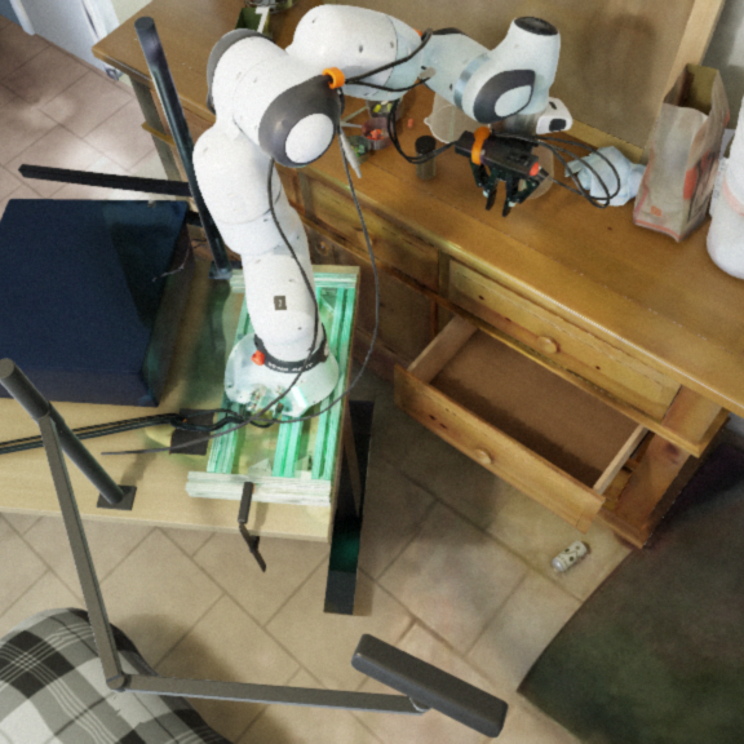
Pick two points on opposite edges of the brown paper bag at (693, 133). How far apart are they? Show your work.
Physical span ≈ 30.1 cm
Edges: (667, 234), (711, 68)
Span in the image = sqrt((711 - 667)^2 + (234 - 68)^2) = 172 px
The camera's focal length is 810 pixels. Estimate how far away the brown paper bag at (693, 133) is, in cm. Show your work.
Depth = focal length * physical span / span in the image = 810 * 30.1 / 172 = 141.8 cm
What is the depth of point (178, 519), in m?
1.517
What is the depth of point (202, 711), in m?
2.074
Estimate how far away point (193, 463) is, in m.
1.572
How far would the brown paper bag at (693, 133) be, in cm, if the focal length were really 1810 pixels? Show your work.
Depth = focal length * physical span / span in the image = 1810 * 30.1 / 172 = 316.8 cm
